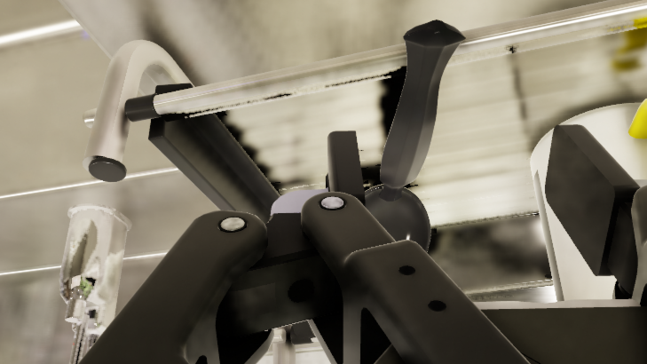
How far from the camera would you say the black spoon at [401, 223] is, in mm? About 403 mm
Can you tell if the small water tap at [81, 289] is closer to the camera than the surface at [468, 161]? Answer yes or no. No
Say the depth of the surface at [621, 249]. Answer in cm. About 13.0 cm
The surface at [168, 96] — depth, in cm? About 28.2 cm
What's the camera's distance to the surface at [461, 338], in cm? About 8.1 cm
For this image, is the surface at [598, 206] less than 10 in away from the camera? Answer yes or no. Yes
